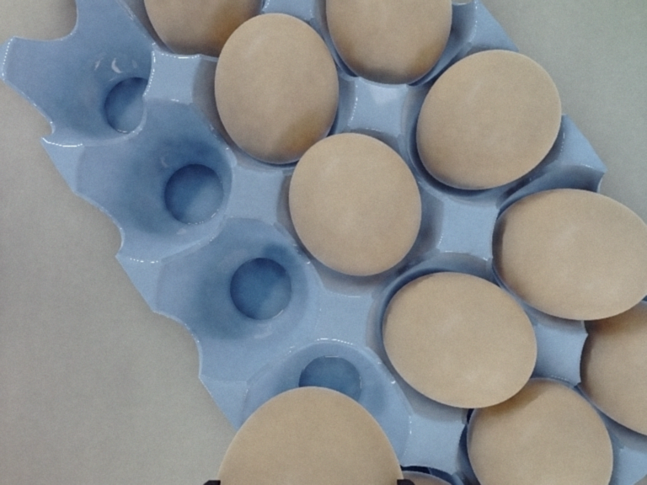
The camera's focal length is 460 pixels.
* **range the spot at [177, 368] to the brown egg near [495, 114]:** 0.146 meters.
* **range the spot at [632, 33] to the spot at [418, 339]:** 0.160 meters.
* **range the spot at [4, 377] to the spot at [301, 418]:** 0.154 meters.
